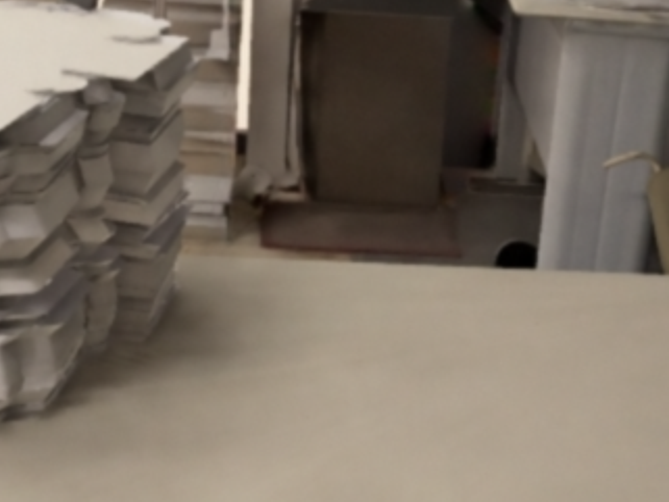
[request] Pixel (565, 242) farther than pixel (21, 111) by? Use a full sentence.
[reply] From the viewpoint, pixel (565, 242) is farther than pixel (21, 111) by approximately 6.8 feet.
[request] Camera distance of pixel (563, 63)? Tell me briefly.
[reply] The z-distance from the camera to pixel (563, 63) is 10.3 feet.
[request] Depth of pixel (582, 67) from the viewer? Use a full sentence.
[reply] Seen from the camera, pixel (582, 67) lies at a depth of 10.3 feet.
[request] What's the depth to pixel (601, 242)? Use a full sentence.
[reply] The distance from the camera to pixel (601, 242) comes out to 10.7 feet.
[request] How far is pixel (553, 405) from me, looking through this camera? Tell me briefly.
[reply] Pixel (553, 405) has a depth from the camera of 4.5 feet.
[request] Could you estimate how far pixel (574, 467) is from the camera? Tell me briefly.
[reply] The z-distance from the camera to pixel (574, 467) is 4.2 feet.
